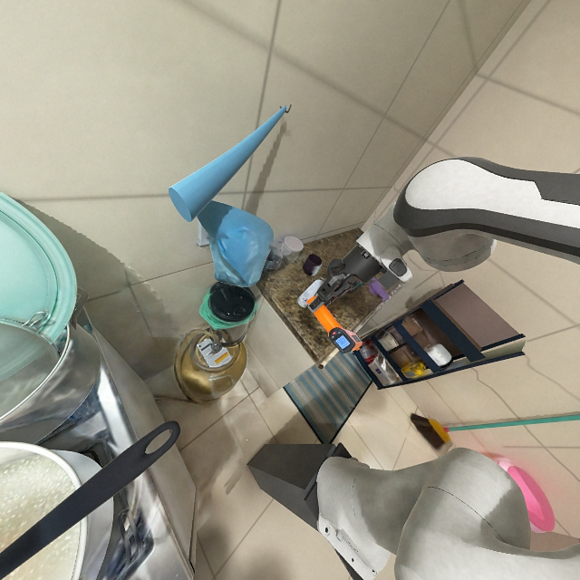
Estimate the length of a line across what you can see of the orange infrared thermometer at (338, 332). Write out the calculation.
True size ≈ 14.0 cm
Edge pixels: (316, 310), (356, 350)
Apparent size = √((356 − 316)² + (350 − 310)²) = 57 px
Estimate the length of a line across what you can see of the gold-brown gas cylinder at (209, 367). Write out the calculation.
True size ≈ 34.9 cm
Edge pixels: (179, 361), (242, 374)
Apparent size = √((242 − 179)² + (374 − 361)²) = 64 px
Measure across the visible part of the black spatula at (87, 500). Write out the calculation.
True size ≈ 3.2 cm
Edge pixels: (78, 488), (95, 509)
Apparent size = √((95 − 78)² + (509 − 488)²) = 27 px
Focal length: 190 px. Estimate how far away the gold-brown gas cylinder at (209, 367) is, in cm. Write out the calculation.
Distance from the camera = focal length × true size / apparent size = 190 × 34.9 / 64 = 103.6 cm
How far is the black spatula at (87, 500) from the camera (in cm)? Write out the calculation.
Distance from the camera = focal length × true size / apparent size = 190 × 3.2 / 27 = 22.5 cm
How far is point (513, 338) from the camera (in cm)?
106.8
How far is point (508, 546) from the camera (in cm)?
21.0
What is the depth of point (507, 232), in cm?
17.7
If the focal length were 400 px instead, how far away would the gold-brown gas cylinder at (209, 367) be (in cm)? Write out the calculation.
Distance from the camera = focal length × true size / apparent size = 400 × 34.9 / 64 = 218.1 cm
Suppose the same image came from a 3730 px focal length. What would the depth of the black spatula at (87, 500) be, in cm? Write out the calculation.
Distance from the camera = focal length × true size / apparent size = 3730 × 3.2 / 27 = 442.1 cm
